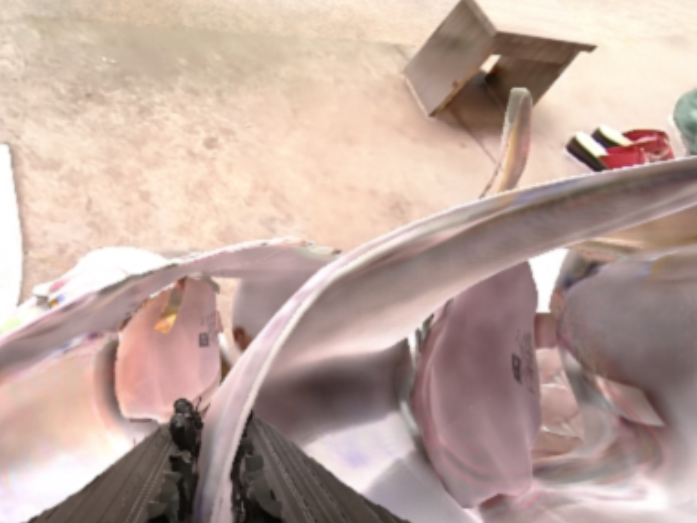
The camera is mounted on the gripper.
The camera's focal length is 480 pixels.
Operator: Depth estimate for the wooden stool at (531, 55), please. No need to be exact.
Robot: I'd estimate 116 centimeters.
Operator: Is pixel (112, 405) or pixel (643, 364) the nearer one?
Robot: Pixel (112, 405).
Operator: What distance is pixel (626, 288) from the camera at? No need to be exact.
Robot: 24 centimeters from the camera.
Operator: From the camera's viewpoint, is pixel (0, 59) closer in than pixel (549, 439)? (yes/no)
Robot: no
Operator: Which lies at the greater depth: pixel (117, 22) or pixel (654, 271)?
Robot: The farther one is pixel (117, 22).
